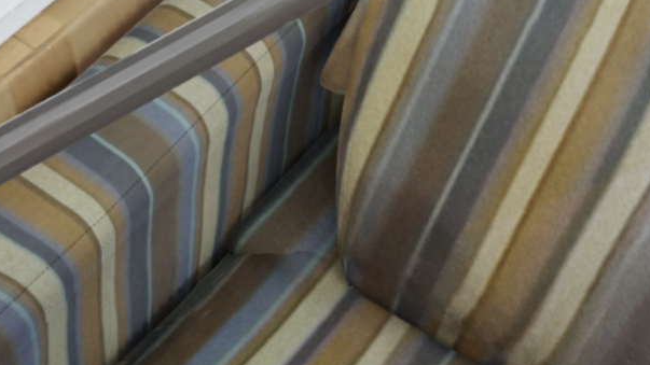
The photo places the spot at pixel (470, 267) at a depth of one hundred four centimetres.
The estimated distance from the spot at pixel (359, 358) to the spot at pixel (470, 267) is thirteen centimetres.
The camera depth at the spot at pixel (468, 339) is one hundred seven centimetres.
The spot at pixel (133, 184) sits ninety-four centimetres from the camera.
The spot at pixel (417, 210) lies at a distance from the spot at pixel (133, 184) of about twenty-five centimetres.
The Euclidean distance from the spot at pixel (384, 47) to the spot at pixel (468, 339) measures twenty-six centimetres.
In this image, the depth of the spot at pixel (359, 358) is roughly one hundred eight centimetres.
